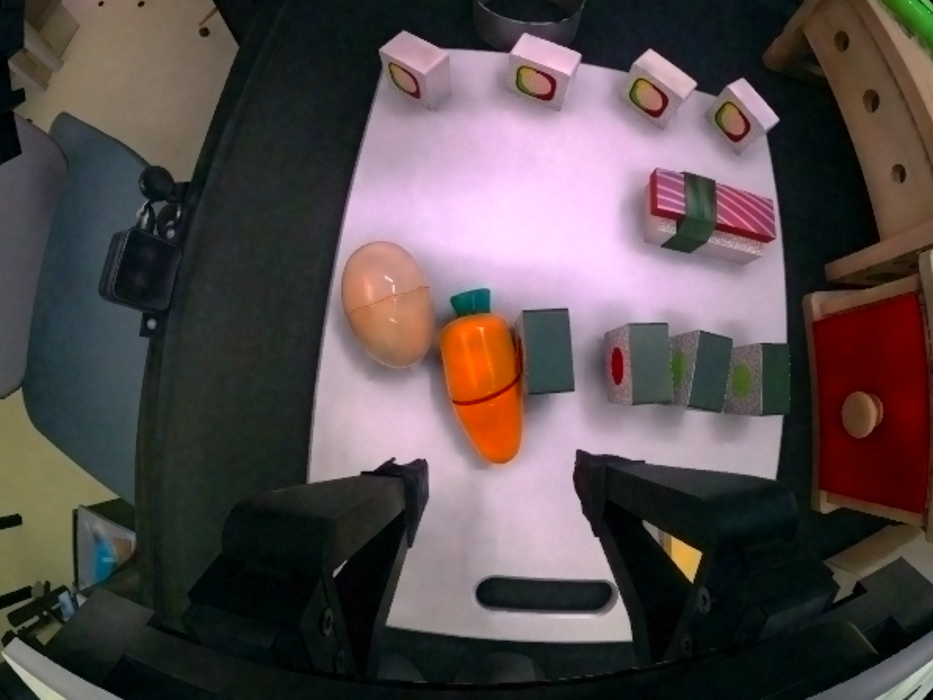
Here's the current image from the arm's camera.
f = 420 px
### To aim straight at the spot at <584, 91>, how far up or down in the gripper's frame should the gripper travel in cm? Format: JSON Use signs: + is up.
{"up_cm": 17.1}

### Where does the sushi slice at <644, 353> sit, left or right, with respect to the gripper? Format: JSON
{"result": "right"}

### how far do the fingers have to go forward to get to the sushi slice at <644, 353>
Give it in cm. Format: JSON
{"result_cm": 4.8}

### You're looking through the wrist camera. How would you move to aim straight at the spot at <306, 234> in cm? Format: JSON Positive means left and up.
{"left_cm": 10.9, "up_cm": 7.8}

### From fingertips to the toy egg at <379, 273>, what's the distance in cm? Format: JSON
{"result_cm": 9.5}

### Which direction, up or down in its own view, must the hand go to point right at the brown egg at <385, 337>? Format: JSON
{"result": "up"}

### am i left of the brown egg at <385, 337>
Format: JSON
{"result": false}

